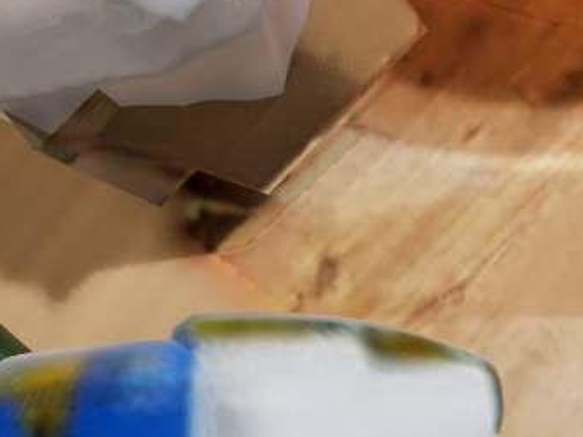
Point column 304, row 66 is less than 6 inches from camera, true? True or false? false
Could you work out the distance between point column 47, row 356 and point column 378, row 432? I need it in inches. 1.8
How far do you reckon point column 383, row 363 is from point column 468, row 411? I need it in inches. 0.5
Under 4 inches from the camera, point column 332, row 12? True or false? false
